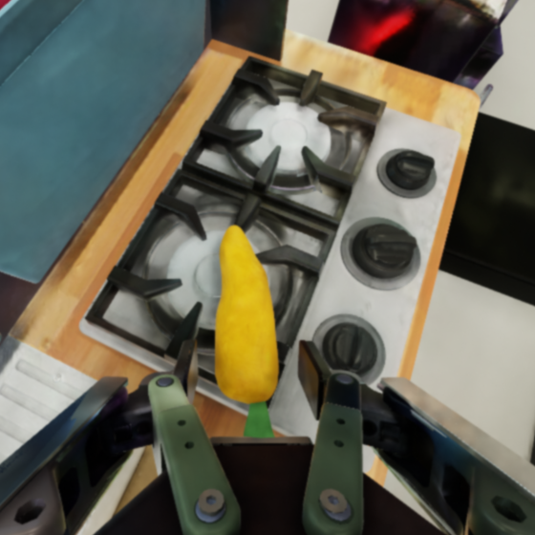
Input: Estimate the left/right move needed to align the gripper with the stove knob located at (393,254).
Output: 105 millimetres right
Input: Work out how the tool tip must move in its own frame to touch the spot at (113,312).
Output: 94 millimetres left, 6 millimetres up and 55 millimetres forward
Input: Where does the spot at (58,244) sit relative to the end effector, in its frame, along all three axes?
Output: 118 millimetres left, 57 millimetres up and 39 millimetres forward
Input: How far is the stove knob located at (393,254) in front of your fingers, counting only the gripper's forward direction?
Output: about 62 millimetres
